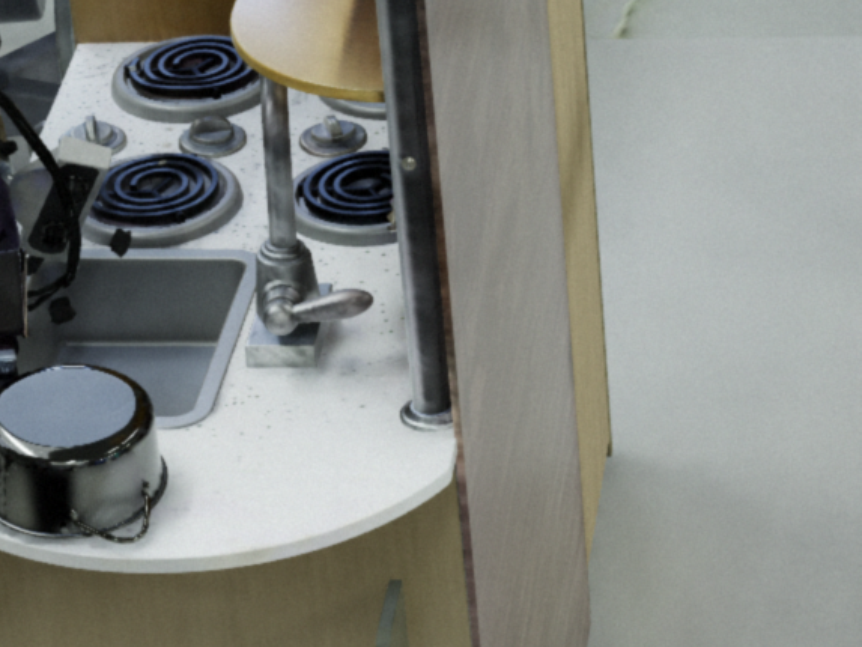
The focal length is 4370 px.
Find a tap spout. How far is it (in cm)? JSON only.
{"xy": [276, 191], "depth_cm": 306.6}
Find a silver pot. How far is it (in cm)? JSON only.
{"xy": [94, 423], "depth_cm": 292.2}
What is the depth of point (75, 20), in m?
3.58
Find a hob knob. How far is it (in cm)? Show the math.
Location: (218, 125)
Edge pixels: (189, 130), (234, 130)
Apparent span = 234 - 189 = 45 px
Physical span: about 3.5 cm
Distance = focal length * physical span / apparent span = 4370 * 3.5 / 45 = 339.9 cm
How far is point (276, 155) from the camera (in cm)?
305.2
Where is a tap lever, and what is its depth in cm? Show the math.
Location: (286, 315)
Edge pixels: (263, 310), (365, 310)
Apparent span = 365 - 263 = 102 px
Physical span: about 7.2 cm
Distance = focal length * physical span / apparent span = 4370 * 7.2 / 102 = 308.5 cm
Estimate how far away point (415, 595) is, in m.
3.06
